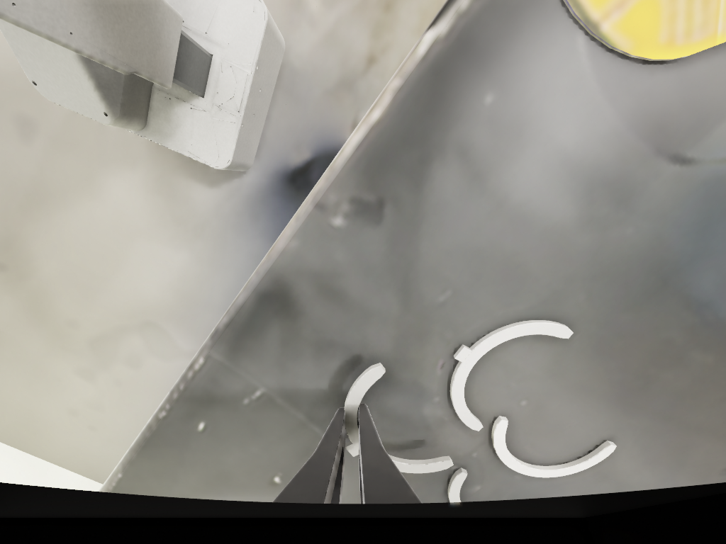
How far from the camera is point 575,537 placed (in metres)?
0.018

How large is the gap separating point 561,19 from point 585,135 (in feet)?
0.125

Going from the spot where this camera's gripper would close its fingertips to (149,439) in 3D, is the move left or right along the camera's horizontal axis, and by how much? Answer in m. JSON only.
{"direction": "left", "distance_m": 0.112}

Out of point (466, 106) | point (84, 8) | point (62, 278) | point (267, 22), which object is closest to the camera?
point (466, 106)

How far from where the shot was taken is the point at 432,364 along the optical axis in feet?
0.426

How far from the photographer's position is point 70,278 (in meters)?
1.283

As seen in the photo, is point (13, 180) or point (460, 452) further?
point (13, 180)

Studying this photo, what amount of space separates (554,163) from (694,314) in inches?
4.07

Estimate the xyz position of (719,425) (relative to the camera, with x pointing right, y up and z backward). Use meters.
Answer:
(0.196, -0.084, -0.145)

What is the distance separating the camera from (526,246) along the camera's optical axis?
4.36 inches

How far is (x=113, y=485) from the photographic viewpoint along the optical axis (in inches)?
6.18

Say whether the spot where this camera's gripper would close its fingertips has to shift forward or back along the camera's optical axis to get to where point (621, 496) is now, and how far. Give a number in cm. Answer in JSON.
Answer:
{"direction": "back", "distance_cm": 11.3}

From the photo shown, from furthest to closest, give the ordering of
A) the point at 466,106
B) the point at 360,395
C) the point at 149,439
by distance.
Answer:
the point at 149,439 → the point at 360,395 → the point at 466,106

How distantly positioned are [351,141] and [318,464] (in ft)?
0.364

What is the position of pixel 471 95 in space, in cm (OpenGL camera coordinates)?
(3.8, 6.2, -9.2)

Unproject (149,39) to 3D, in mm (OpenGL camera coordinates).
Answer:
(-457, 500, -567)

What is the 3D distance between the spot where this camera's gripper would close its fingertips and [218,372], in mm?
70

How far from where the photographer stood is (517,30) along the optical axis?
8.7cm

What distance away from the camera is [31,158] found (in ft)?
3.627

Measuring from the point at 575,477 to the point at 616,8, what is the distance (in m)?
0.223

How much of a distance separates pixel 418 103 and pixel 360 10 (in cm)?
123.4

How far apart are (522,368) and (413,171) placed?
11.0 centimetres

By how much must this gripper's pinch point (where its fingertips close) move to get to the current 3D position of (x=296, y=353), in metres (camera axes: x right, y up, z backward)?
(-0.027, 0.029, -0.003)

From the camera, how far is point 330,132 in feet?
3.549

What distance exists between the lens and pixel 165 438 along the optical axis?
14.5 centimetres

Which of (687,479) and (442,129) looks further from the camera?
(687,479)

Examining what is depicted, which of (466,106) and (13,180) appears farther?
(13,180)
